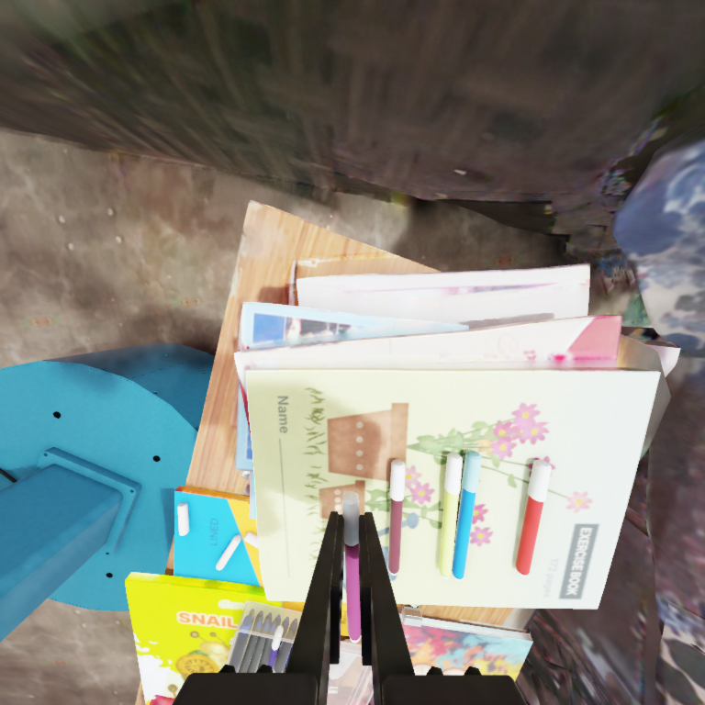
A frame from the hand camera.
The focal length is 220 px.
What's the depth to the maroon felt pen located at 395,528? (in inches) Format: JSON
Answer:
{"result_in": 5.5}
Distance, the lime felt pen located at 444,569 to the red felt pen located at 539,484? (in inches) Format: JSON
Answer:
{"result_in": 3.3}
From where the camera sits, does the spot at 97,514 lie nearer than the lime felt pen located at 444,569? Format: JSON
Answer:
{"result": false}
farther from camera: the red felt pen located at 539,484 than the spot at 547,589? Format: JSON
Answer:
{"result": false}
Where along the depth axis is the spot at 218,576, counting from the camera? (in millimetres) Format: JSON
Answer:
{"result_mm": 260}
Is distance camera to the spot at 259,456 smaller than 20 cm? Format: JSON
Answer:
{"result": true}
